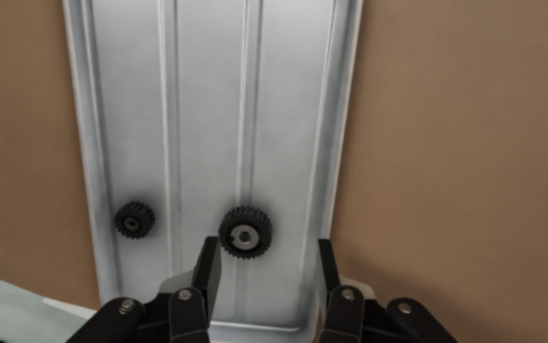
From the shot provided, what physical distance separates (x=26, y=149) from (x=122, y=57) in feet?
0.29

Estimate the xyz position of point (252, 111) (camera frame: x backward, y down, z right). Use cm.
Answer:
(-19.6, -3.4, -1.2)

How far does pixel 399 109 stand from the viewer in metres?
0.19

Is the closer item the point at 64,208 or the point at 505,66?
the point at 505,66

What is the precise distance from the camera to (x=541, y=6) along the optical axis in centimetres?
17.3

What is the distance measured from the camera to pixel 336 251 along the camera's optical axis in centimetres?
23.0

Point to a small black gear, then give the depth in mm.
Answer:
(139, 214), 212 mm

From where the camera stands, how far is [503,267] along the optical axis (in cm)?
22.8

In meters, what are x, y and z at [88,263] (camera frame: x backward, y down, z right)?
(-0.244, 0.064, -0.128)

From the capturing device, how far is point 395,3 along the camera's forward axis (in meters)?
0.17

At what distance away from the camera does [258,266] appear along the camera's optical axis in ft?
0.76

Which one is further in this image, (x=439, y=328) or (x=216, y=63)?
(x=216, y=63)

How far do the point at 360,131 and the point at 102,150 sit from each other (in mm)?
151

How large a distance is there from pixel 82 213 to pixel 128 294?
66mm

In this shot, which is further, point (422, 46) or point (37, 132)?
point (37, 132)

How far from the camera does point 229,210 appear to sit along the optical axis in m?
0.22

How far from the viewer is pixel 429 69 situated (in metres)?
0.19

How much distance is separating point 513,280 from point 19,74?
327 millimetres
